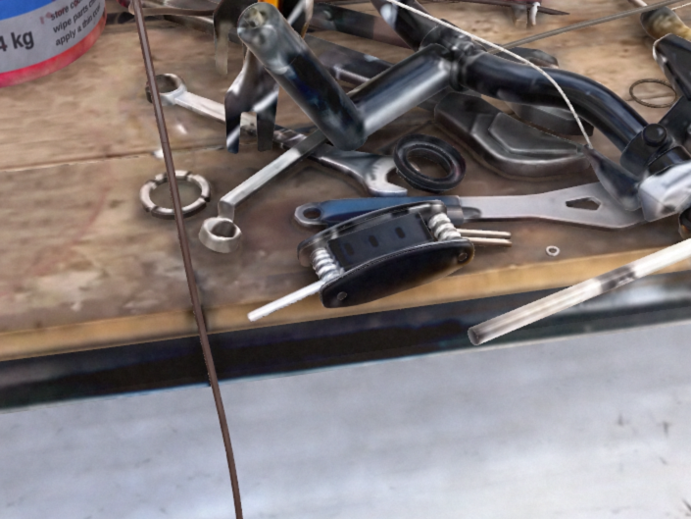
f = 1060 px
The distance from the bicycle handlebar @ [649, 161] to the silver open-end spanner @ [370, 170] is 16 cm.
In camera coordinates, the silver open-end spanner @ [370, 170] has a depth of 64 cm.
The silver ring spanner @ [299, 150] is at a depth of 65 cm.
The distance from the camera to the surface at [579, 176] is 65 cm.
The camera sees the bicycle handlebar @ [649, 161] at a depth of 59 cm.
The z-distance from the camera to the surface at [350, 189] is 64 cm.
The vector from the surface at [579, 176] to the silver ring spanner @ [299, 150] has a length of 17 cm.
From where the picture was taken, the surface at [40, 2] is about 70 cm away.
